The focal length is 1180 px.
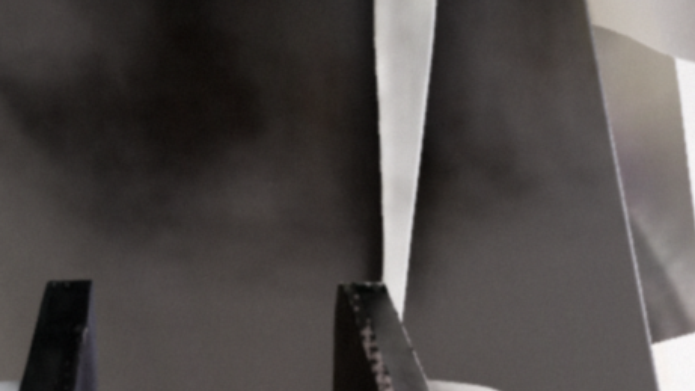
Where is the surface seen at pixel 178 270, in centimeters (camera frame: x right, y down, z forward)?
(-4.1, 1.8, 28.3)

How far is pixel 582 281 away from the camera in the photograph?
0.978ft

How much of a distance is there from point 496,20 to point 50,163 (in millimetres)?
108

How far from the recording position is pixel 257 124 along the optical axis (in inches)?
10.92

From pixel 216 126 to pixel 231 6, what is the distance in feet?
0.09

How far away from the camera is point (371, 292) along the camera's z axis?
17.4cm

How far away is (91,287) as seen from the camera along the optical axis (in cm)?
17.0

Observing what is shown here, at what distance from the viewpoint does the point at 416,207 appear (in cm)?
28.8

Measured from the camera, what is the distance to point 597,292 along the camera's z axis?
299 millimetres

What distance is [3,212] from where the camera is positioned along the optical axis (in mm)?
273

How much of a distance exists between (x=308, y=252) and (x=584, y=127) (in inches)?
2.78

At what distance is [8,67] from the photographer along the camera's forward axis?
0.27 metres

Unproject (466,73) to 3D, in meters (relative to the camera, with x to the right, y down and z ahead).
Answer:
(0.027, -0.028, 0.281)

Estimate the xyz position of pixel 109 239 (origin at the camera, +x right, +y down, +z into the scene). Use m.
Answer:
(-0.057, 0.010, 0.279)

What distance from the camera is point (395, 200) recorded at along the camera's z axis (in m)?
0.28
